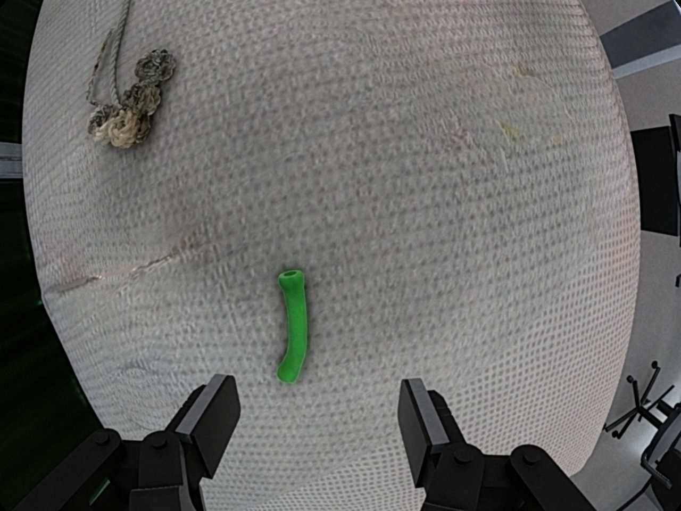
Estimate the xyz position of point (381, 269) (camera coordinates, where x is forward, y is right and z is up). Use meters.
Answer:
(0.186, 0.027, -0.009)

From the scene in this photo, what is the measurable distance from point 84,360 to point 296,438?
23.2 centimetres

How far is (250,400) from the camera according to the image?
205mm

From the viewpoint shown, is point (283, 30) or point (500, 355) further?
point (500, 355)

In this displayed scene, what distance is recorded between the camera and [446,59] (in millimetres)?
160

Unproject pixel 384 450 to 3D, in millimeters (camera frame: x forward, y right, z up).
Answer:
(217, 39, -173)

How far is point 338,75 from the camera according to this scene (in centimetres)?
16.3

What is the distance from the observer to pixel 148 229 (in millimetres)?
180

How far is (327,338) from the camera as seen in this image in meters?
0.20

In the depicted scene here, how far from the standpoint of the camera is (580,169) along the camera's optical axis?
173mm

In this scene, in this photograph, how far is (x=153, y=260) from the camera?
0.18 m

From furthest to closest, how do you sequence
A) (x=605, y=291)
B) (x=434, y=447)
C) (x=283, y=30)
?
(x=605, y=291) > (x=283, y=30) > (x=434, y=447)

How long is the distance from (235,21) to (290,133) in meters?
0.10

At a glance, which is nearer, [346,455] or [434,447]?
[434,447]

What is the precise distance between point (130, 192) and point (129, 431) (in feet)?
0.84

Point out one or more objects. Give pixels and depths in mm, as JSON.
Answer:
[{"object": "knotted rope", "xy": [106, 126], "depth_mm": 141}, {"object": "green tube", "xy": [298, 333], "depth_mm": 181}]

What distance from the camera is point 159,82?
155 millimetres

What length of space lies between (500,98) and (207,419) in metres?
0.24
